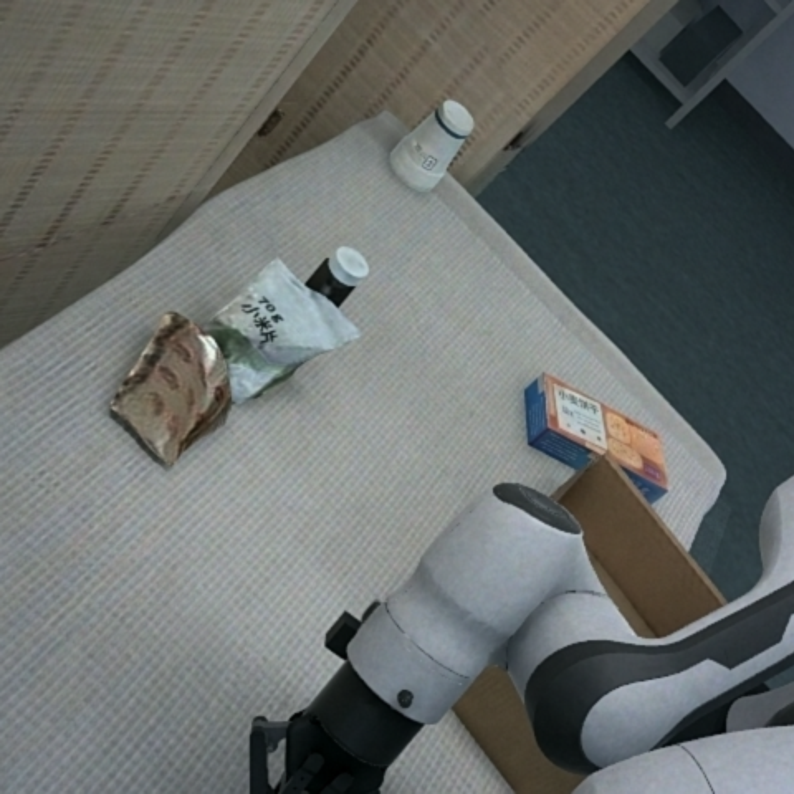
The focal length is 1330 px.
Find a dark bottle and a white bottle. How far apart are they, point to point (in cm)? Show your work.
Dark bottle: at (330, 283), depth ~ 135.7 cm
White bottle: at (417, 154), depth ~ 179.1 cm
Offset in the image plane ~ 21.7 cm
Depth offset = 179.1 - 135.7 = 43.4 cm
Distance = sqrt(offset in the image plane**2 + depth offset**2) = sqrt(21.7**2 + 43.4**2) = 48.5 cm
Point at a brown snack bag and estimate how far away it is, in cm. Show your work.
Pixel: (187, 401)
Edges: (135, 429), (218, 346)
Apparent span = sqrt((218 - 135)**2 + (429 - 346)**2) = 117 px
Actual span ~ 11.7 cm
Distance from the camera = focal length * actual span / apparent span = 1330 * 11.7 / 117 = 133.0 cm
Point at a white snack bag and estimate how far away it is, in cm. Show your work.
Pixel: (283, 313)
Edges: (248, 286), (297, 367)
Apparent span = sqrt((297 - 248)**2 + (367 - 286)**2) = 95 px
Actual span ~ 10.1 cm
Distance from the camera = focal length * actual span / apparent span = 1330 * 10.1 / 95 = 141.4 cm
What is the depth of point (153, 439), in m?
1.271
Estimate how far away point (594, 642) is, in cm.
91.4
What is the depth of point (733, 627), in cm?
92.7
